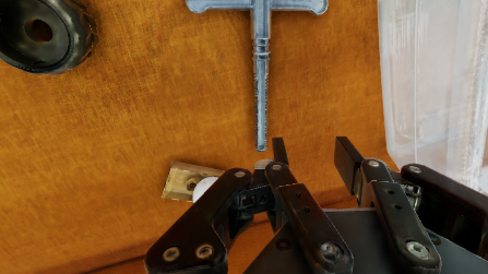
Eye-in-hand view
[request] What move in the plane at right angles to the fingers makes the tool tip face the spot at (125,241) head-on (centimetres)? Leave out the unit. Positive means right and down.
[reply] (-18.8, 15.0)
[request] How far ahead along the tool axis is the black toy wheel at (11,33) from the TCP (centimetres)? Leave out the unit.
[reply] 2.5
[request] To point the jaws dead-on at the black toy wheel, how much should they move horizontally and vertically in the tool frame (centimetres)? Leave out the unit. Positive means right and down.
[reply] (-19.4, -7.6)
[request] What distance separates the spot at (125,241) from the camera (centimetres)? Leave out the unit.
[reply] 28.6
